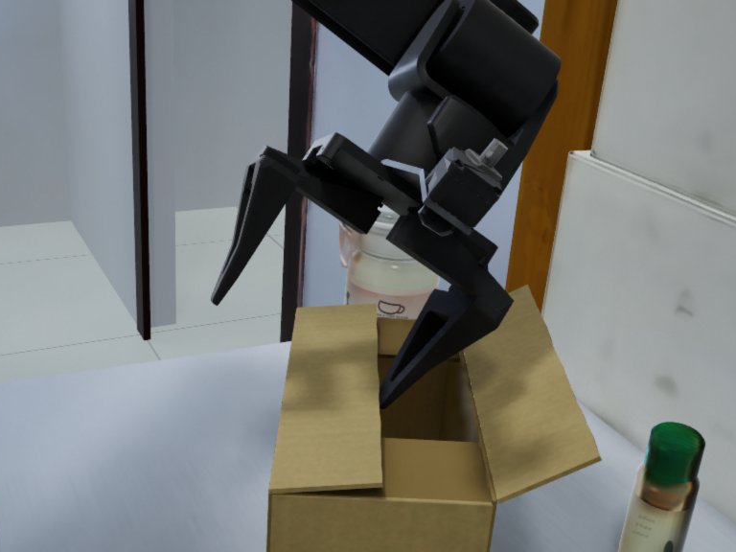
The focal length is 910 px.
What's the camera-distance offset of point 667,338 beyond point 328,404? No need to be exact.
19 cm
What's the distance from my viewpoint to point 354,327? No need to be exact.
56 cm
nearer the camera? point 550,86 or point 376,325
point 550,86
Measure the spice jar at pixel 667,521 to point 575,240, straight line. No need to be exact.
28 cm
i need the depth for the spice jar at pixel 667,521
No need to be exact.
53 cm
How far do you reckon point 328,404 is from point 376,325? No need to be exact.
10 cm
